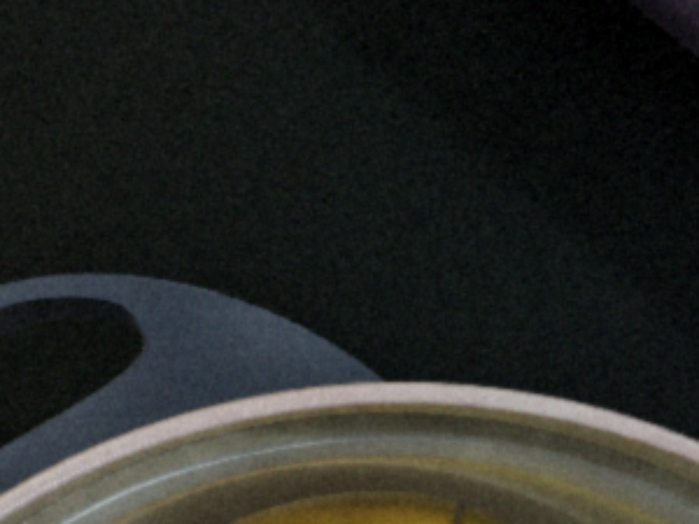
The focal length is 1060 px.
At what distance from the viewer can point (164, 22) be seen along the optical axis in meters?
0.147

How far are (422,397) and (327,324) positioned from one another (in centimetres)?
6.1

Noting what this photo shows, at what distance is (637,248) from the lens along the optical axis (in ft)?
0.475

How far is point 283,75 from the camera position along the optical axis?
0.480 ft

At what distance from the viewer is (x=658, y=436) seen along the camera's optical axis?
3.14 inches

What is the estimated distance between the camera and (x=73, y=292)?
89 millimetres

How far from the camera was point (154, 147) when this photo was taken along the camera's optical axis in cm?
14.3

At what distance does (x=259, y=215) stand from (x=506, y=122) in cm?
3.6

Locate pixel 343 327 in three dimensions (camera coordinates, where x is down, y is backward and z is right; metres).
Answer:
(0.009, -0.139, -0.001)

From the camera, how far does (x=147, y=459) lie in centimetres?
8.4

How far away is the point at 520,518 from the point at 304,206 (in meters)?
0.049

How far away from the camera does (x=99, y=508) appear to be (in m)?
0.083

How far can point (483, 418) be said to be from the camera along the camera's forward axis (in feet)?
0.284

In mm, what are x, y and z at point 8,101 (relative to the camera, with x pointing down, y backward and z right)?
(-22, -143, -46)

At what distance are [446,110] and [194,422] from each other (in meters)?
0.081

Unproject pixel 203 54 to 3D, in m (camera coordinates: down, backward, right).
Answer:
(-0.028, -0.146, -0.020)
